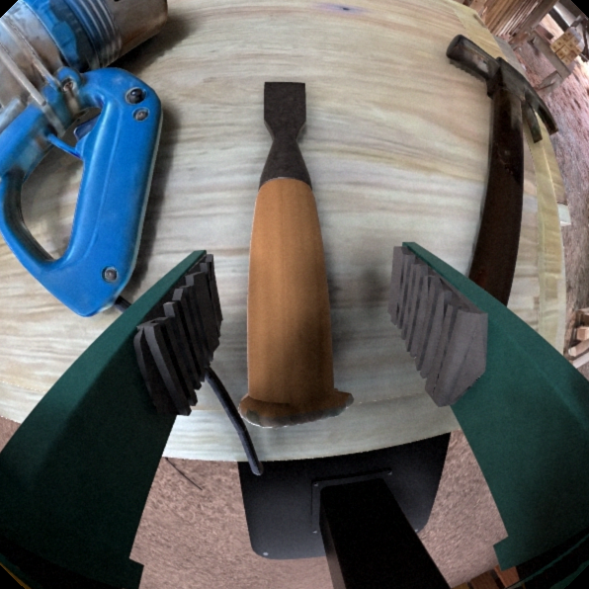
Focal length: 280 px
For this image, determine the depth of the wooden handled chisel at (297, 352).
about 0.106 meters
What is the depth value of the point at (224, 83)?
about 0.144 meters
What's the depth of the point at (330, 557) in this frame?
about 0.333 meters
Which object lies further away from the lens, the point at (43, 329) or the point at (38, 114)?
the point at (43, 329)
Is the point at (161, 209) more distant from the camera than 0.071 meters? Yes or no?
yes
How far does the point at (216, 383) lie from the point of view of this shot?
about 0.133 meters
